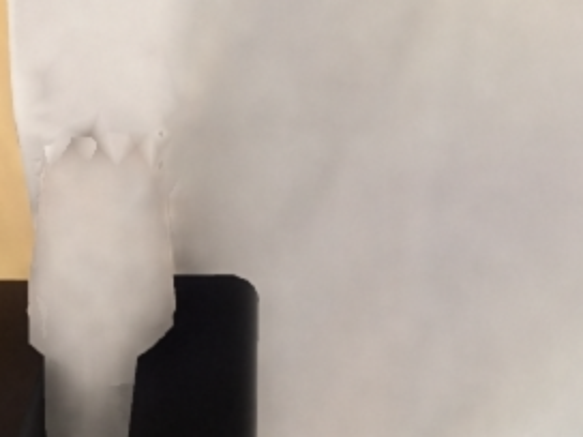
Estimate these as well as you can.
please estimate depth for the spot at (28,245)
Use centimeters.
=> around 17.6 centimeters
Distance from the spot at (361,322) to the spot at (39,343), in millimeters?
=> around 52 millimeters
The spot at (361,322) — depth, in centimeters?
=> around 12.1 centimeters
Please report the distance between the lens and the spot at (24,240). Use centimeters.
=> around 17.6 centimeters
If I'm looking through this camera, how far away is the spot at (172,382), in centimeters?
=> around 7.2 centimeters
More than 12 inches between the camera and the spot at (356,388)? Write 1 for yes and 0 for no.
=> 0
